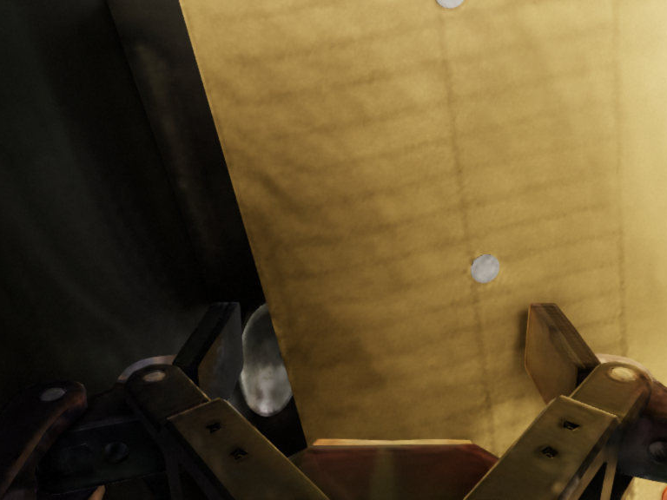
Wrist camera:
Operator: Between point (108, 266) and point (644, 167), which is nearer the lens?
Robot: Point (644, 167) and point (108, 266) differ in depth, and the closer of them is point (644, 167).
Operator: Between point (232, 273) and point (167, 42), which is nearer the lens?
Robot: Point (167, 42) and point (232, 273) differ in depth, and the closer of them is point (167, 42).
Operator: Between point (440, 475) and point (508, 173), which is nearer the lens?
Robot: Point (508, 173) and point (440, 475) differ in depth, and the closer of them is point (440, 475).
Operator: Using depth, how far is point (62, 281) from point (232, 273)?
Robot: The distance of point (62, 281) from point (232, 273) is about 118 millimetres.
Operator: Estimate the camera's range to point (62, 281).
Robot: The range from the camera to point (62, 281) is 156 millimetres.
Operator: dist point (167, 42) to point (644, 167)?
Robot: The estimated distance from point (644, 167) to point (167, 42) is 188 millimetres.
